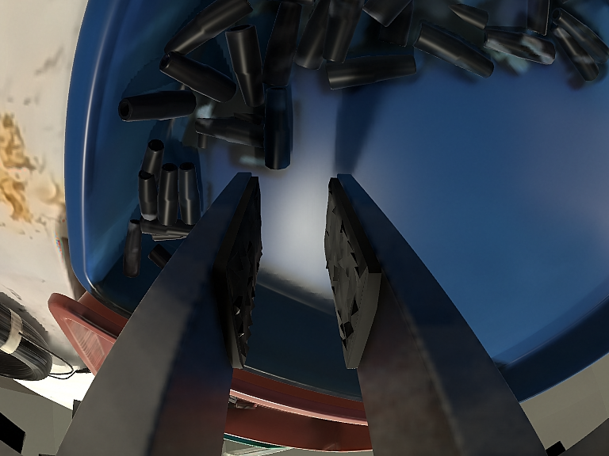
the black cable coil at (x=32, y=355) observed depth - 6.1 in
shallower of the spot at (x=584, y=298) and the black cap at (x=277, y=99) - the black cap at (x=277, y=99)
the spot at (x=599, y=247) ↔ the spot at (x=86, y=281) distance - 9.8 in
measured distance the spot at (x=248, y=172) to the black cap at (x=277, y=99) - 0.9 in
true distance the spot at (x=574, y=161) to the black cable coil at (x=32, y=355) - 15.2 in
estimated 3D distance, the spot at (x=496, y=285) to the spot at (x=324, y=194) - 4.0 in
